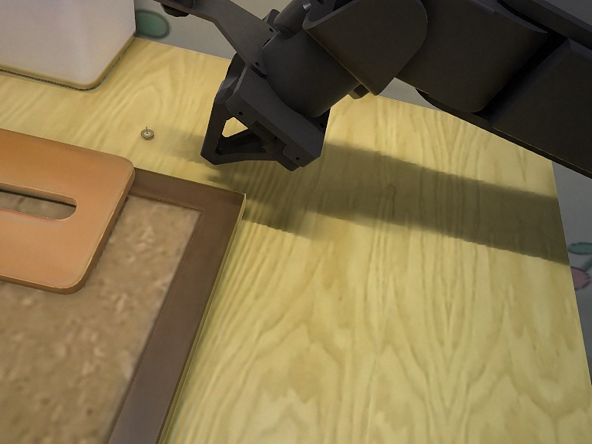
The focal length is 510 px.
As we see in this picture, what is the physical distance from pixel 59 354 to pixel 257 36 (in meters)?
0.224

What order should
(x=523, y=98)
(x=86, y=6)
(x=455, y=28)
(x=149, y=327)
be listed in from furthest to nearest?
(x=86, y=6), (x=149, y=327), (x=523, y=98), (x=455, y=28)

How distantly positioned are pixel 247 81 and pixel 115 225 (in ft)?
0.471

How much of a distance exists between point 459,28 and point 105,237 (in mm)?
253

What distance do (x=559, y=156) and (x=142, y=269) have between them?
27.4 cm

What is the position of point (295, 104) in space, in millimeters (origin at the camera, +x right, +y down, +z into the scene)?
(0, -72, 311)

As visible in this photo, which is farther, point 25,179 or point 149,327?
point 25,179

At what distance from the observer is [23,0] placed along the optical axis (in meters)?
0.398

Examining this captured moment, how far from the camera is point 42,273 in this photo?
31.6 cm

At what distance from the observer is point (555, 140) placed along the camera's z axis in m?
0.300

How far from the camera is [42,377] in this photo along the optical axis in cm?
28.5

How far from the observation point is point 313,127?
1.056 feet

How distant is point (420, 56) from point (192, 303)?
19.9 cm

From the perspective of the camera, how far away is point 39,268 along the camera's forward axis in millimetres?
318

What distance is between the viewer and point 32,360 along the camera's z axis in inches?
11.44

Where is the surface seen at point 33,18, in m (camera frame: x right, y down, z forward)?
(-0.211, -0.164, 0.409)

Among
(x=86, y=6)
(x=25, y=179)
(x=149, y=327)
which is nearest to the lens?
(x=149, y=327)

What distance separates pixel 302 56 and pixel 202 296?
0.160m

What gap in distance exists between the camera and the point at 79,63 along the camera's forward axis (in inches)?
17.21

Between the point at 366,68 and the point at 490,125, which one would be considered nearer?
the point at 366,68

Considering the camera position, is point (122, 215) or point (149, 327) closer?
point (149, 327)

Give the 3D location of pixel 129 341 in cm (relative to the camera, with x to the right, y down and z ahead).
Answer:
(-10.0, 7.2, 30.5)

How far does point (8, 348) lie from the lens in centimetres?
29.3
